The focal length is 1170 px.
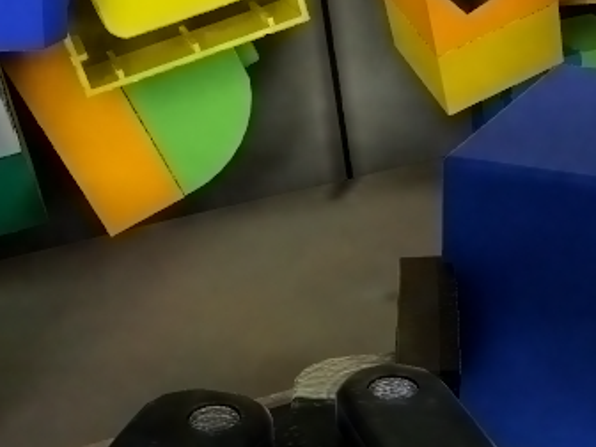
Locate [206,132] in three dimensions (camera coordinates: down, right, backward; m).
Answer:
(-0.021, -0.021, -0.275)

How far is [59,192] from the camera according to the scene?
30.5 centimetres

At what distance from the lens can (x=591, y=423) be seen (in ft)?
0.517

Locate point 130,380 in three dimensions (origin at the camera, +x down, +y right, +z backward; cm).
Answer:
(3.2, -3.4, -24.4)

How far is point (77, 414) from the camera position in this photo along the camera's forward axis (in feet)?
0.774

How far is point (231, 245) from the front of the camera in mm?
296

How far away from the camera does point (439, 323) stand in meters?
0.142

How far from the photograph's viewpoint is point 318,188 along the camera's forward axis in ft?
1.054

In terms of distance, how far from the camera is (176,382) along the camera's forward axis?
0.791 feet

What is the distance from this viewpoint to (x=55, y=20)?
8.69 inches

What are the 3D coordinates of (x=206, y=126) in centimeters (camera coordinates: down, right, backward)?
(-2.2, -2.1, -27.5)

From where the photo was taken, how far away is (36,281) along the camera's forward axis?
0.964 ft
